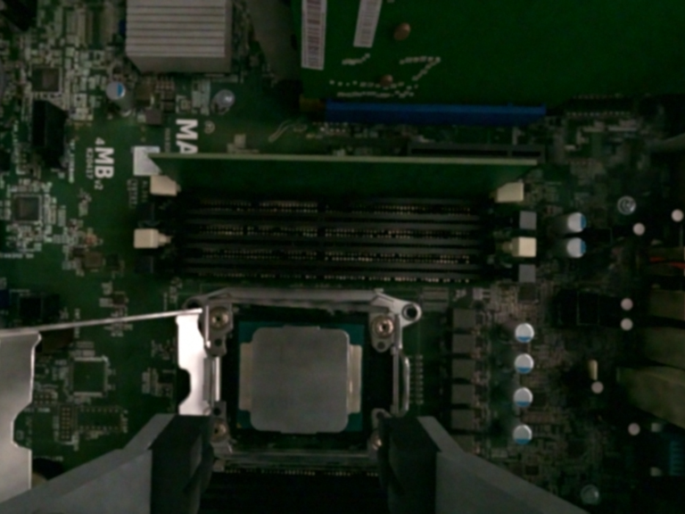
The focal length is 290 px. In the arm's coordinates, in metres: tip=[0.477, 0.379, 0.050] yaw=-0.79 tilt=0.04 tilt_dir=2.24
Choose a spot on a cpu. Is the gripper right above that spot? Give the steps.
Cpu: pixel (317, 358)
Spot straight below the gripper: (301, 380)
Offset right in the picture: about 0.007 m
Offset up in the picture: about 0.010 m
Picture right, in the arm's axes = (cos(yaw), sin(yaw)) = (cos(-0.79), sin(-0.79)) = (0.704, -0.710)
Picture up, in the arm's axes = (-sin(yaw), cos(yaw)) = (0.710, 0.704)
Move = offset right * picture right + offset up * picture up = 0.007 * (0.704, -0.710) + 0.010 * (0.710, 0.704) = (0.012, 0.002) m
Goal = tip + move = (0.477, 0.379) + (0.012, 0.002) = (0.489, 0.381) m
Length of the move = sqrt(0.012^2 + 0.002^2) = 0.012 m
Lined up (within 0.02 m)? 0.012 < 0.02, so yes
